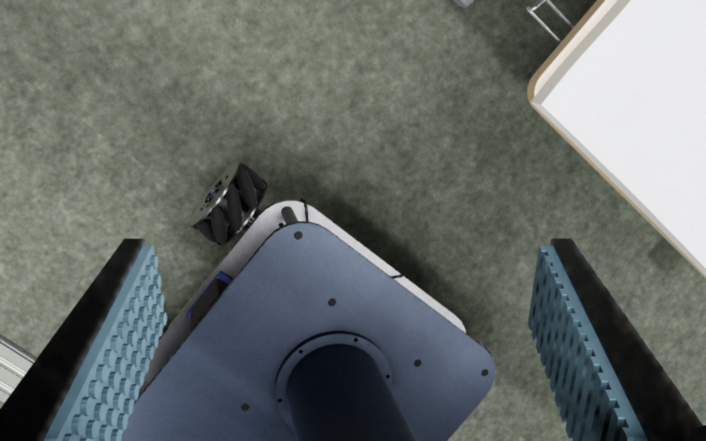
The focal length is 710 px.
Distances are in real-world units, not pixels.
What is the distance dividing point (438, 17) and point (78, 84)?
2.105 ft

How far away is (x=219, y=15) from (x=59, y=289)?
1.863 ft

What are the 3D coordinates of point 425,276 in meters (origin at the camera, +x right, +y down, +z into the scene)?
(0.146, 0.112, 1.425)

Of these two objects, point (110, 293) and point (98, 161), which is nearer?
point (110, 293)

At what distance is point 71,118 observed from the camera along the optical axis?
1199mm

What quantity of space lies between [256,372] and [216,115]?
1.498 feet

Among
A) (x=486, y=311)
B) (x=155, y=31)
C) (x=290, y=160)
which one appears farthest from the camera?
(x=486, y=311)

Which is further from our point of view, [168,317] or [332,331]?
[168,317]

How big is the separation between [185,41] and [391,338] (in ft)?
2.00

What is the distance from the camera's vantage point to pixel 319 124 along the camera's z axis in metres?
1.29

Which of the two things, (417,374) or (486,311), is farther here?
(486,311)

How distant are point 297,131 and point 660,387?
119.7 cm

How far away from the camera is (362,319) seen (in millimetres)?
1123

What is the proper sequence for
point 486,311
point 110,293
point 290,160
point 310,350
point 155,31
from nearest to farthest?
point 110,293, point 310,350, point 155,31, point 290,160, point 486,311

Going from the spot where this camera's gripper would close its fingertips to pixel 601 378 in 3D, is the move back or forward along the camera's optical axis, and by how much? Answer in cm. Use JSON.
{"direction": "back", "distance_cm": 5.7}

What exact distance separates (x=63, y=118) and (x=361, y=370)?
0.66m

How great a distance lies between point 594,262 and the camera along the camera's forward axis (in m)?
1.50

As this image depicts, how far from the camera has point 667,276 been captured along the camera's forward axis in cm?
155.3

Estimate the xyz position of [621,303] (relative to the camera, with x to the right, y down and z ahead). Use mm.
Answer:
(589, 182, 1547)

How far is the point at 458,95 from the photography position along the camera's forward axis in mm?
1335

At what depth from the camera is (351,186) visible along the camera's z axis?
1340mm

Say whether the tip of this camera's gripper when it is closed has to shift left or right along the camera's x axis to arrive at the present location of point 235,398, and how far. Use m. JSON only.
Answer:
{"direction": "left", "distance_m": 0.184}

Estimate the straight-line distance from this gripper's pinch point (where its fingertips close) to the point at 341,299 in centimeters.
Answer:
93.6

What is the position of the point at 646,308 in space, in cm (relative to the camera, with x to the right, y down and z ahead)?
(65.1, 19.5, 156.4)

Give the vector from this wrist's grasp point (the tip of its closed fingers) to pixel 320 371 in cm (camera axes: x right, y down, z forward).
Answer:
(-4.7, 21.5, 86.4)

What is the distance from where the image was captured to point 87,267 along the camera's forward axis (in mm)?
1274

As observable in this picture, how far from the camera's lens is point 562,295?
141mm
